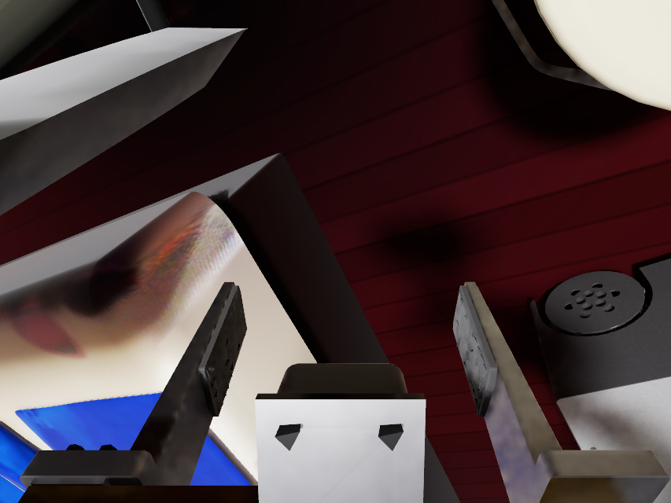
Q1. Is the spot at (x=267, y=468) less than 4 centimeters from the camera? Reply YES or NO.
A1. NO

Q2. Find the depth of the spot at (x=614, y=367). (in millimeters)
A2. It's about 649 millimeters away.

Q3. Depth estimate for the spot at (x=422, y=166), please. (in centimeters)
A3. The spot at (x=422, y=166) sits about 83.1 centimeters away.

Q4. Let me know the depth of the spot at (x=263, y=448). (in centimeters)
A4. 6.6 centimeters, roughly.

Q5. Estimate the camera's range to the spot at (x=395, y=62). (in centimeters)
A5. It's 74.3 centimeters away.

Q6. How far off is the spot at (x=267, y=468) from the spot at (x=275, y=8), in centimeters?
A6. Roughly 83.7 centimeters.

